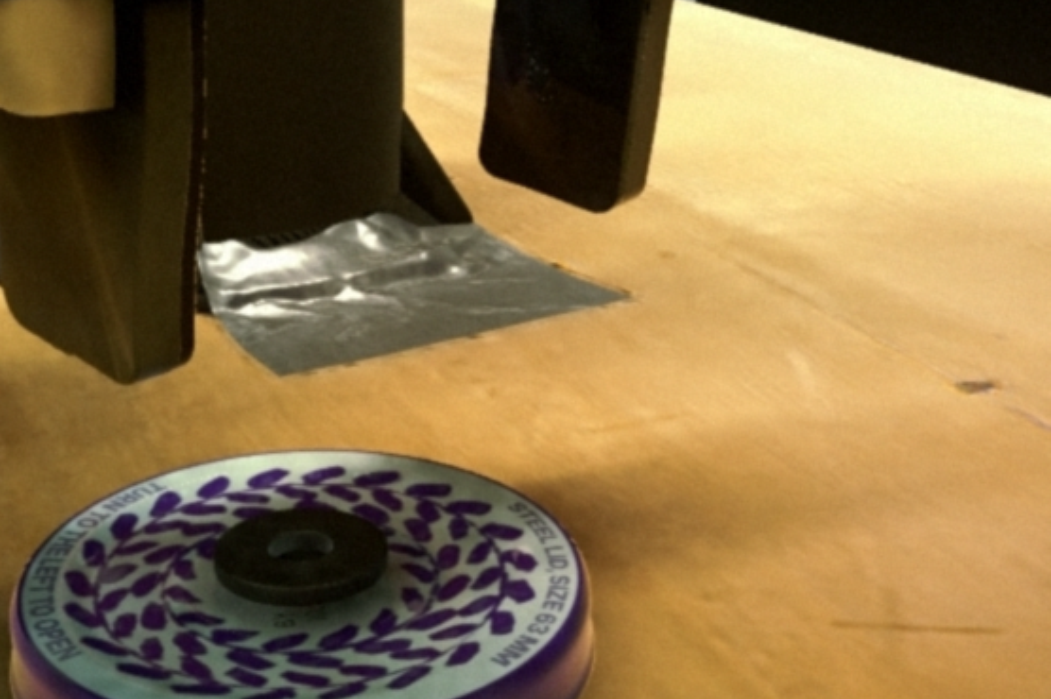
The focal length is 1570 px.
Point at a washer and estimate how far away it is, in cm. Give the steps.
Location: (326, 531)
Opposite edges: (214, 557), (388, 557)
Apparent size = 388 − 214 = 174 px
Actual size ≈ 2.0 cm
Distance from the camera = focal length × actual size ÷ apparent size = 1570 × 2.0 ÷ 174 = 18.0 cm
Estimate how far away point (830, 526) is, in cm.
20.2
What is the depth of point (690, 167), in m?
0.368
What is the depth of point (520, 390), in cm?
24.7
